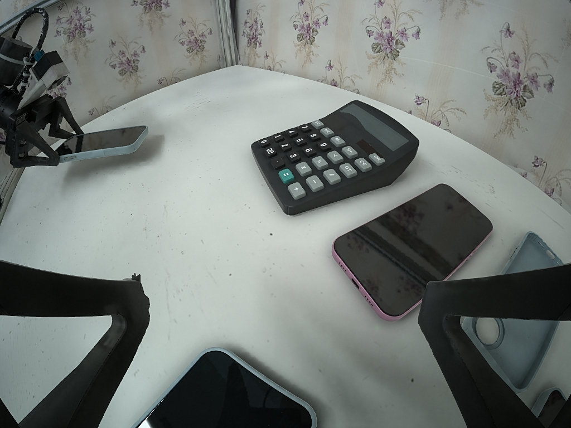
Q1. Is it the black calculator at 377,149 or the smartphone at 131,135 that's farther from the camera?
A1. smartphone

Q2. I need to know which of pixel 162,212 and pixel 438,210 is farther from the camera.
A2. pixel 162,212

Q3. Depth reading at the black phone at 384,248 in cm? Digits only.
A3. 16.1

